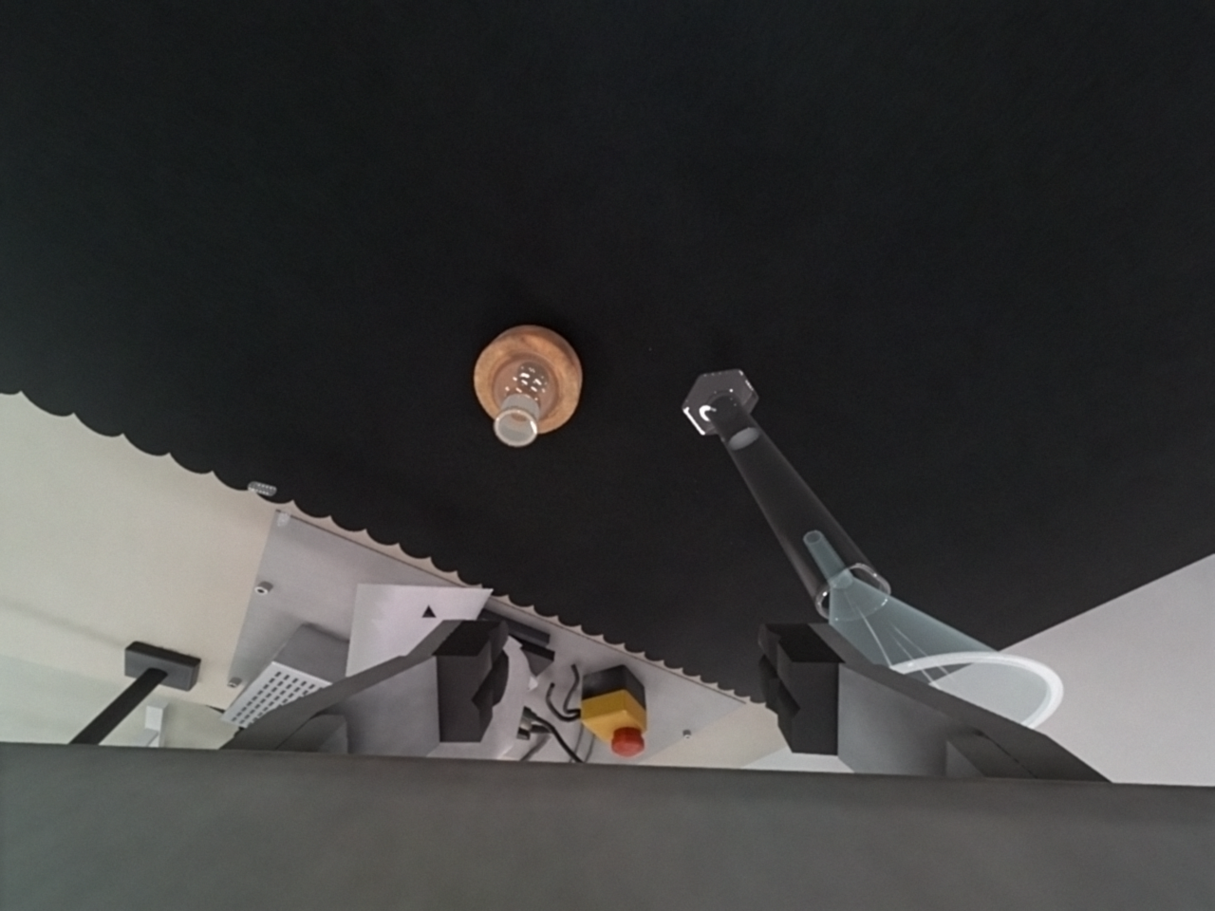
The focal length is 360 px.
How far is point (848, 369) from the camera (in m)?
0.293
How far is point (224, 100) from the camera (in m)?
0.210
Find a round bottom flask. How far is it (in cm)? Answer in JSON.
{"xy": [520, 395], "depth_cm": 22.9}
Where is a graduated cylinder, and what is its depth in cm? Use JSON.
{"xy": [766, 477], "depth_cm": 19.5}
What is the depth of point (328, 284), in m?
0.260
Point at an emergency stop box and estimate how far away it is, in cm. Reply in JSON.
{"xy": [621, 719], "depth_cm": 47.2}
